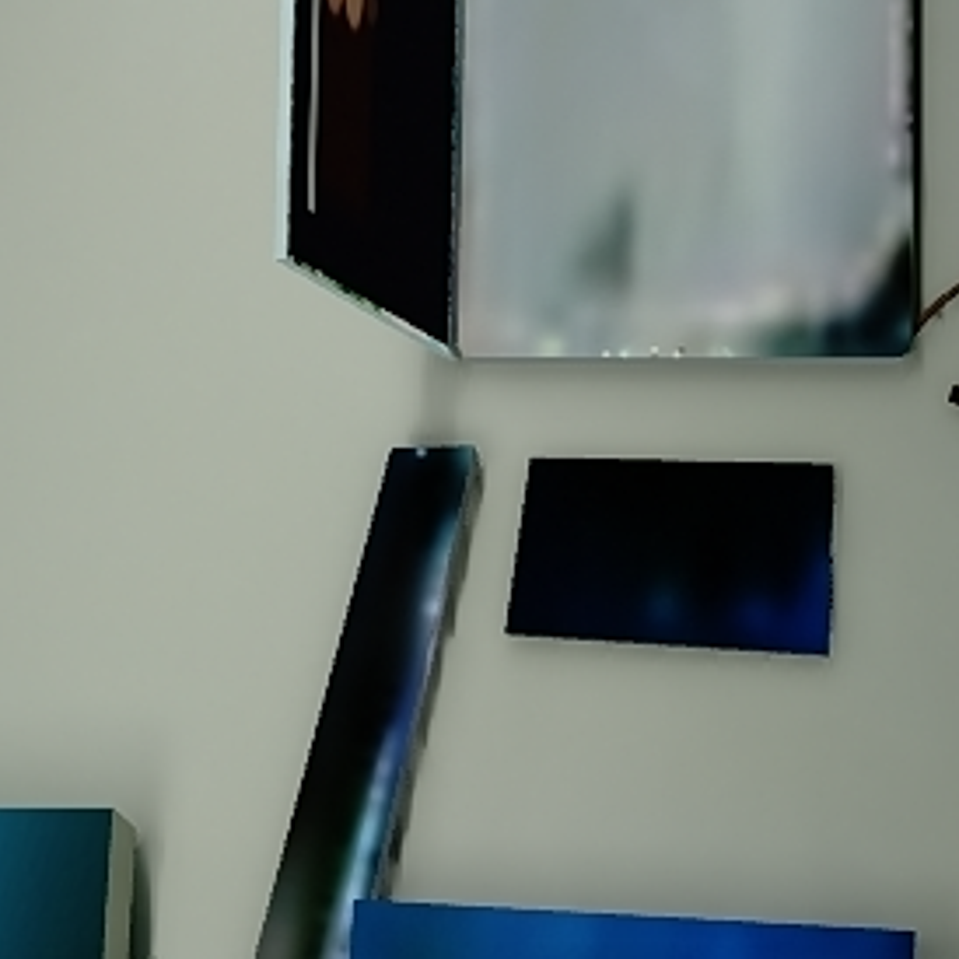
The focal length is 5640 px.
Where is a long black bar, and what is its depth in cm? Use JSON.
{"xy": [355, 761], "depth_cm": 288.7}
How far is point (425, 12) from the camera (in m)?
2.915
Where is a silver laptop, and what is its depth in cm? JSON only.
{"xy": [488, 89], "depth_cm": 296.5}
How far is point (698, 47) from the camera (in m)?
2.958
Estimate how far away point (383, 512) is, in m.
2.912
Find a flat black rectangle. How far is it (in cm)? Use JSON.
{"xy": [663, 526], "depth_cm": 291.5}
